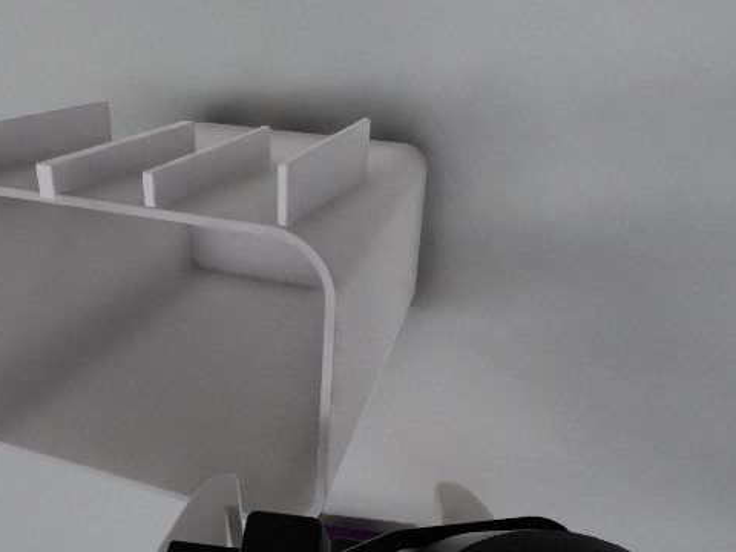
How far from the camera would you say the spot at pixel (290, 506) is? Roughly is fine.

Estimated at 13 centimetres.

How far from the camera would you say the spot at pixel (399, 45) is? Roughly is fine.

Estimated at 18 centimetres.

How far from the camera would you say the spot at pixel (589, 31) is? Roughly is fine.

Estimated at 17 centimetres.

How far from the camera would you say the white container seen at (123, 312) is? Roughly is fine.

Estimated at 19 centimetres.

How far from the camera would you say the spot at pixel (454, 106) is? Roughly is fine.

Estimated at 18 centimetres.

